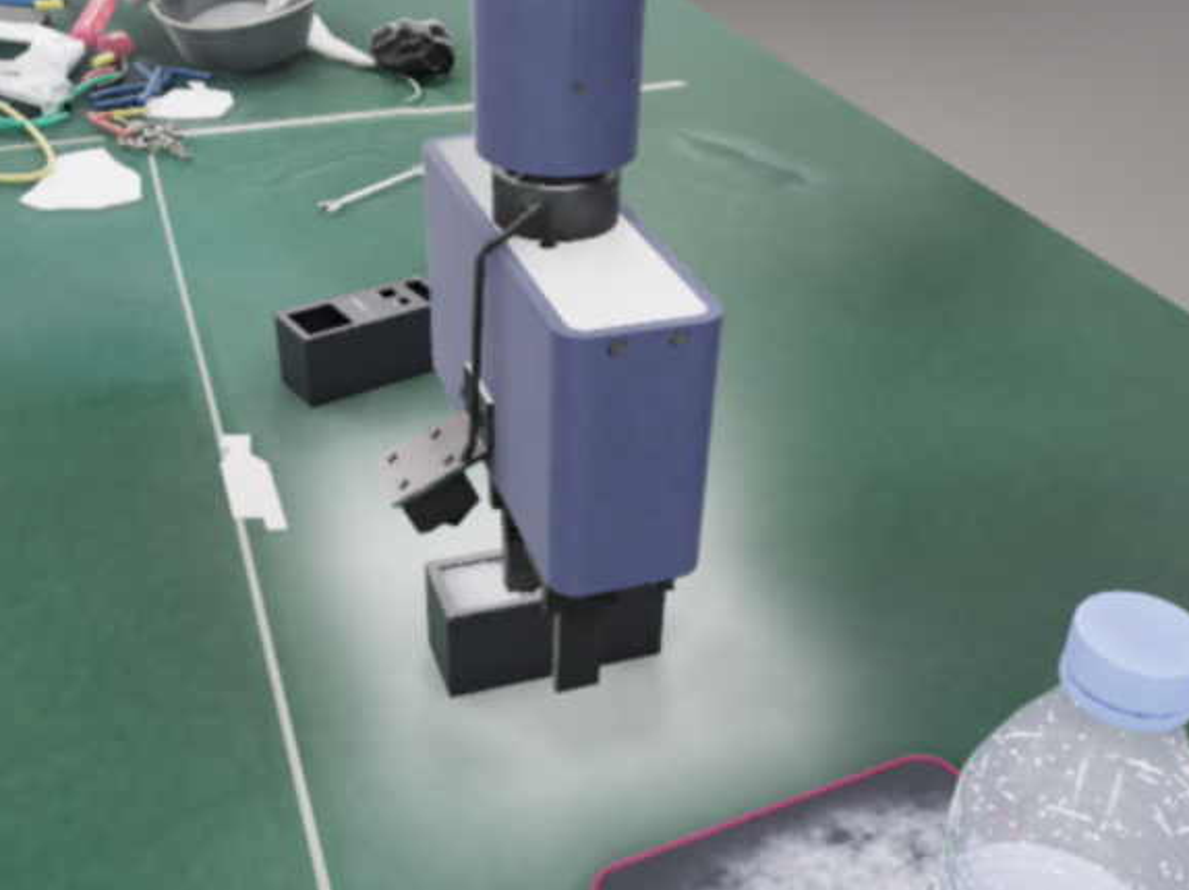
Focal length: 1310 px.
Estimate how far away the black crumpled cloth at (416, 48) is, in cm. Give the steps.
Actual size ≈ 8.2 cm
Edges: (370, 48), (453, 48)
Size in the image = 453 - 370 = 83 px
Distance = focal length · actual size / size in the image = 1310 · 8.2 / 83 = 129.4 cm
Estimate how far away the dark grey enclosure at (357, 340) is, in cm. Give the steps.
Actual size ≈ 5.8 cm
Edges: (345, 294), (371, 390)
Size in the image = √((371 - 345)² + (390 - 294)²) = 99 px
Distance = focal length · actual size / size in the image = 1310 · 5.8 / 99 = 76.7 cm
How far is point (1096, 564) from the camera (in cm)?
64.6
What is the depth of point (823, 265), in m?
0.926
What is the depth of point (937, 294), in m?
0.892
